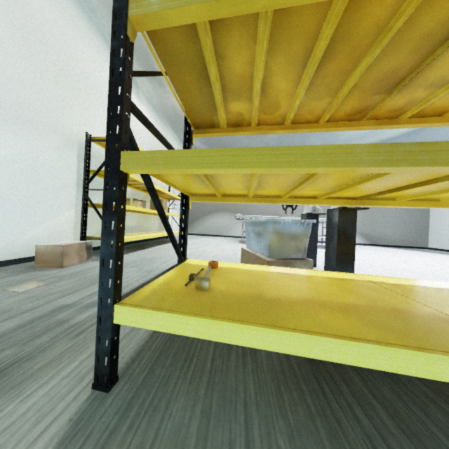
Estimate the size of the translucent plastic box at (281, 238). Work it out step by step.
True size ≈ 57.0 cm
Opposite edges: (245, 238), (309, 238)
Size in the image = 309 − 245 = 64 px
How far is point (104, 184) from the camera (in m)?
0.351
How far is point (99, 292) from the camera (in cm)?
34.9
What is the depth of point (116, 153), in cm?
34.8
